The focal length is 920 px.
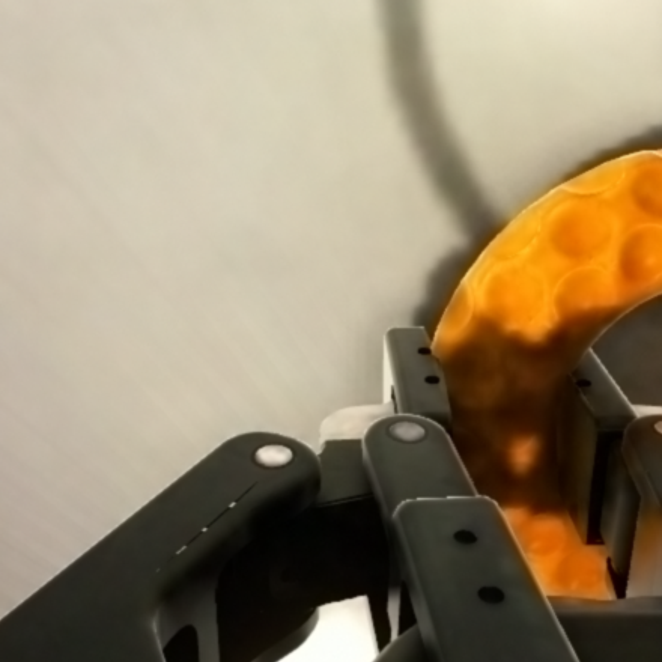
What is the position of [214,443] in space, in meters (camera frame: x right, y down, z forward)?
(-0.024, 0.023, 0.188)

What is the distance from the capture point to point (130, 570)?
0.320 feet

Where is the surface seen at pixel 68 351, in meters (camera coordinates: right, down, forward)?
(-0.052, 0.004, 0.179)

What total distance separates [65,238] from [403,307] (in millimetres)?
65

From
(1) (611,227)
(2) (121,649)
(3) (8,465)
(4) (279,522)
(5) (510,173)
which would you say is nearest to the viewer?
(2) (121,649)

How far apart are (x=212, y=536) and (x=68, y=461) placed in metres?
0.094

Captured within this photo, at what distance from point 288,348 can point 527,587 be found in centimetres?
9.7

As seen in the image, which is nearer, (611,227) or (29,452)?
(611,227)

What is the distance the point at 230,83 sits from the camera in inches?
6.30

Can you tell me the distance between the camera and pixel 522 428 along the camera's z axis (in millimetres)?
151

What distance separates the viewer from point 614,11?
157mm

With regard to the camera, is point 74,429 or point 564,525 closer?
point 564,525

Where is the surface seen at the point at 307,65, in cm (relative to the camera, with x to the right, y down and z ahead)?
(-0.4, -4.7, 15.9)

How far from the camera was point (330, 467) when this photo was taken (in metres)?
0.128

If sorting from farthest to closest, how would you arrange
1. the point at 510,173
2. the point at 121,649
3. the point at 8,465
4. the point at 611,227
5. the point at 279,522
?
1. the point at 8,465
2. the point at 510,173
3. the point at 611,227
4. the point at 279,522
5. the point at 121,649

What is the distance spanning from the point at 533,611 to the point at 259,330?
101mm

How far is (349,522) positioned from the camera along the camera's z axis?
0.121 meters

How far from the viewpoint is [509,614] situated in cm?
8.6

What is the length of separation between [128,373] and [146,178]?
0.131 feet

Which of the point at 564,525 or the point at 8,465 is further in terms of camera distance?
the point at 8,465

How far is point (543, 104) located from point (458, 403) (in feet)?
0.184

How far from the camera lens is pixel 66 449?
18.8 cm

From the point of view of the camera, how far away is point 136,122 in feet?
0.532
